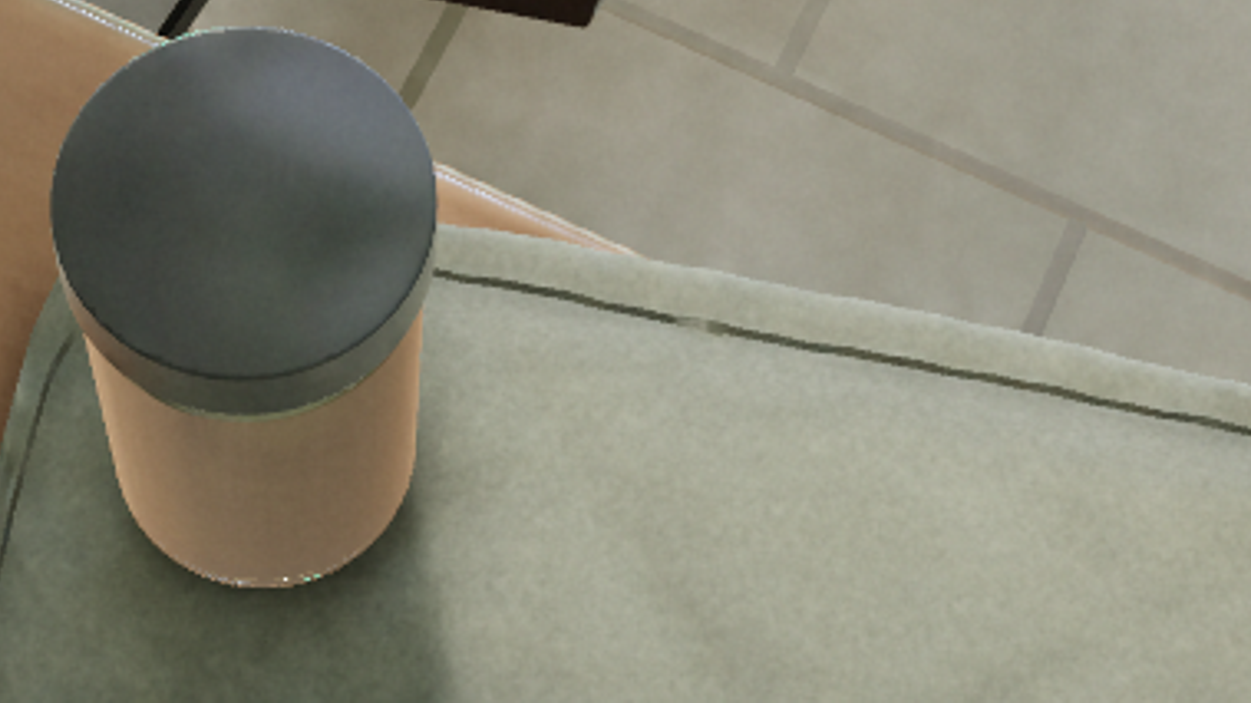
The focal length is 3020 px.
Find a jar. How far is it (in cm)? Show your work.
Position in the image: (236, 265)
Edges: (70, 306), (421, 306)
Size in the image = 421 − 70 = 351 px
True size ≈ 4.0 cm
Distance from the camera = focal length × true size ÷ size in the image = 3020 × 4.0 ÷ 351 = 34.4 cm
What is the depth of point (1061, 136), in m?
1.451
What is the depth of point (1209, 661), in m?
0.426
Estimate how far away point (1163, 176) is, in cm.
144.7
